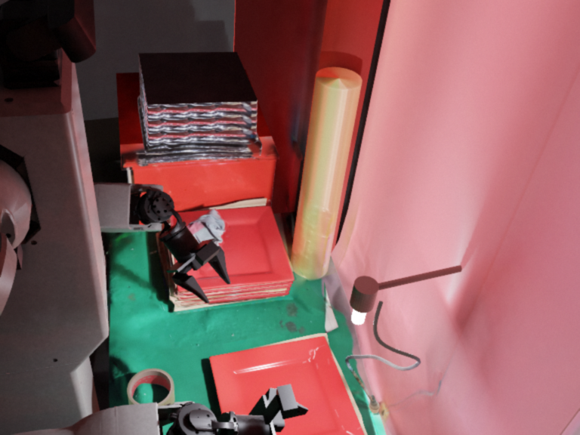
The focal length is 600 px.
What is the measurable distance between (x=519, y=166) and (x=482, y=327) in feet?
0.786

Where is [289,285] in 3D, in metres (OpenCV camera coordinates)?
(-0.001, 0.156, 1.378)

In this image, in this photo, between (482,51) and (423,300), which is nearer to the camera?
(482,51)

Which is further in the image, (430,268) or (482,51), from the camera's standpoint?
(430,268)

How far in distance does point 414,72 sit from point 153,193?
0.545m

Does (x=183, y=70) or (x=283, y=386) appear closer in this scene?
(x=283, y=386)

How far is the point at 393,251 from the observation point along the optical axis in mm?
1161

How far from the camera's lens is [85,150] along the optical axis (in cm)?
85.3

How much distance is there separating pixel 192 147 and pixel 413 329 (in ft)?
2.063

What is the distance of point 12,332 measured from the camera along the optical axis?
878 mm

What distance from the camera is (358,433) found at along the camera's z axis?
3.711ft

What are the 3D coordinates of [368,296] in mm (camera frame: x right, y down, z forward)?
(110, 111, 841)

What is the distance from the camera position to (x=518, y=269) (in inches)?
28.97

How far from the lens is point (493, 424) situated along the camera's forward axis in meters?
0.819

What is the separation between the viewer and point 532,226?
70.4 cm

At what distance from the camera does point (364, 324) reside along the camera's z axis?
132.9 cm

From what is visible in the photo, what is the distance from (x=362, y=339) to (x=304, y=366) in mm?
153
